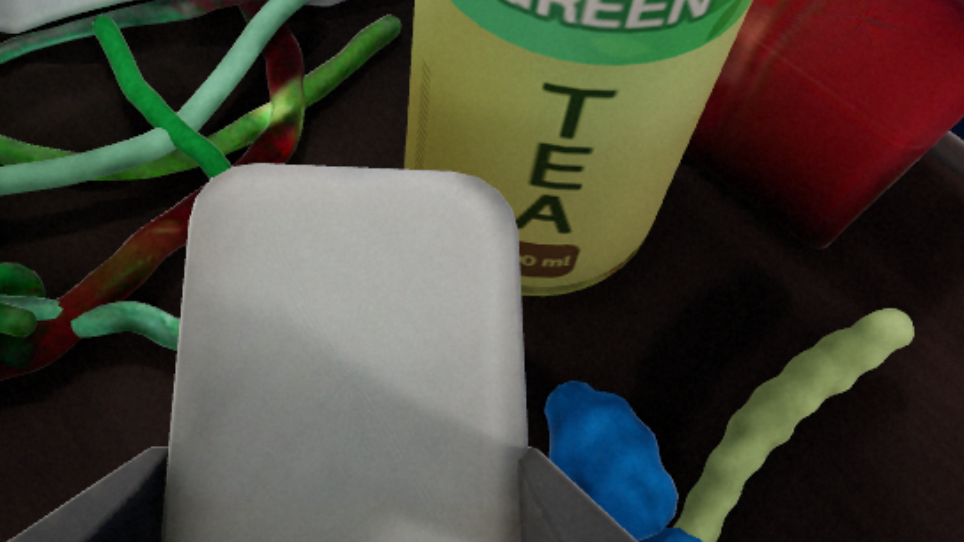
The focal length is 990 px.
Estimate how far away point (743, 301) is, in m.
0.24
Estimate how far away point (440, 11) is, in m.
0.18
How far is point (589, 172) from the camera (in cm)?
19.0
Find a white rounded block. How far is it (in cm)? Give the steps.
Pixel: (406, 406)
Opposite edges: (174, 394), (525, 409)
Size in the image = sqrt((525 - 174)^2 + (409 - 394)^2) = 351 px
Physical size: about 4.0 cm
Depth = focal length * physical size / size in the image = 990 * 4.0 / 351 = 11.3 cm
